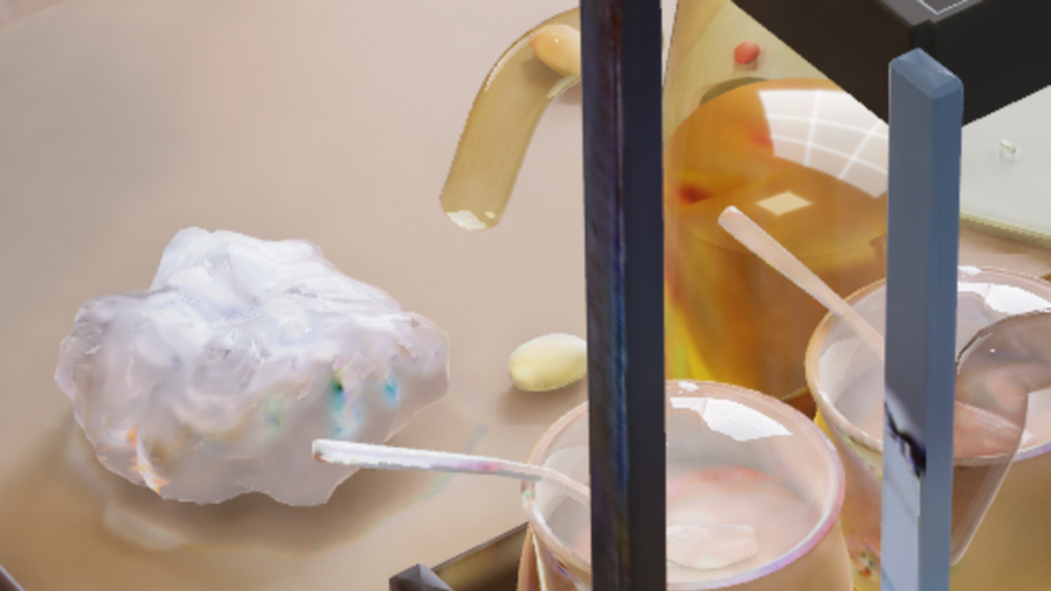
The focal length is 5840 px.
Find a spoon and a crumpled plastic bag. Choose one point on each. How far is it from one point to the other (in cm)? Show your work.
Spoon: pixel (779, 252), depth ≈ 153.7 cm
Crumpled plastic bag: pixel (223, 375), depth ≈ 160.5 cm
Offset across the image ≈ 15.3 cm
Depth offset = 160.5 - 153.7 = 6.8 cm
Total distance = √(offset across the image² + depth offset²) = √(15.3² + 6.8²) = 16.7 cm
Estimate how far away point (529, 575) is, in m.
1.496
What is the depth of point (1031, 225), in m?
1.704
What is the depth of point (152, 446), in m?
1.607
